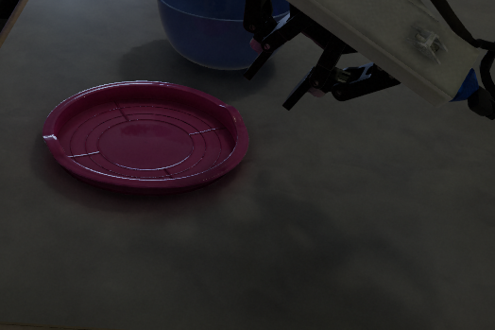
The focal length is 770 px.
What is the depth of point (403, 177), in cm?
63.4
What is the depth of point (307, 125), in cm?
70.8
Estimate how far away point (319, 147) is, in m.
0.67
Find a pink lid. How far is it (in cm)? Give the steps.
Position in the image: (129, 144)
Edge pixels: (43, 138), (248, 138)
Size in the image = 248 - 43 = 205 px
Real size: about 17.2 cm
Distance from the camera = focal length * real size / size in the image = 770 * 17.2 / 205 = 64.6 cm
